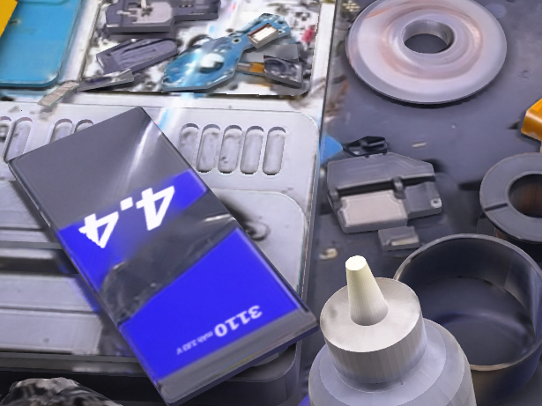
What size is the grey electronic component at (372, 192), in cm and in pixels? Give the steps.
True size ~ 3.3 cm
Opposite edges: (327, 198), (437, 184)
Apparent size = sqrt((437 - 327)**2 + (198 - 184)**2) = 111 px
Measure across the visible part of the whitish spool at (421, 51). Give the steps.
True size ~ 5.3 cm
Opposite edges: (345, 51), (506, 51)
Apparent size = 506 - 345 = 161 px
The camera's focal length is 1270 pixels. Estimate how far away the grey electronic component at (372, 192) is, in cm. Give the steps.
Distance = focal length * true size / apparent size = 1270 * 3.3 / 111 = 37.8 cm
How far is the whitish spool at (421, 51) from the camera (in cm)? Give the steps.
Distance = focal length * true size / apparent size = 1270 * 5.3 / 161 = 41.8 cm
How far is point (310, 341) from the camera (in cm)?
35.5
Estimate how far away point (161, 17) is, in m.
0.428
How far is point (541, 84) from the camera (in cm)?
41.2
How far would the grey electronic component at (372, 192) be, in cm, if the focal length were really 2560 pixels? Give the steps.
Distance = focal length * true size / apparent size = 2560 * 3.3 / 111 = 76.1 cm
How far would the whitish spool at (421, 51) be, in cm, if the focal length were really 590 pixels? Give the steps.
Distance = focal length * true size / apparent size = 590 * 5.3 / 161 = 19.4 cm
